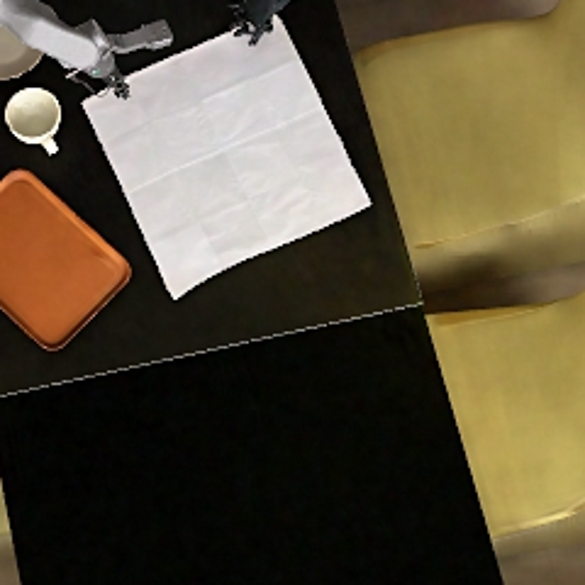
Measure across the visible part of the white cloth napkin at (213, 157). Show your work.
Physical size ≈ 41.0 cm
Edge pixels: (127, 199), (323, 105)
Apparent size = √((323 - 127)² + (199 - 105)²) = 217 px
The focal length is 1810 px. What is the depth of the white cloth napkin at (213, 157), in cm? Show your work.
Depth = focal length · physical size / apparent size = 1810 · 41.0 / 217 = 342.0 cm
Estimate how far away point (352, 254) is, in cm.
329.3
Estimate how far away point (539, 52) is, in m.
3.62
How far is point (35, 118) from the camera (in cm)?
343.1
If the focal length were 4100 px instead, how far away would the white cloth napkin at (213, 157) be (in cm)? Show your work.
Depth = focal length · physical size / apparent size = 4100 · 41.0 / 217 = 774.7 cm
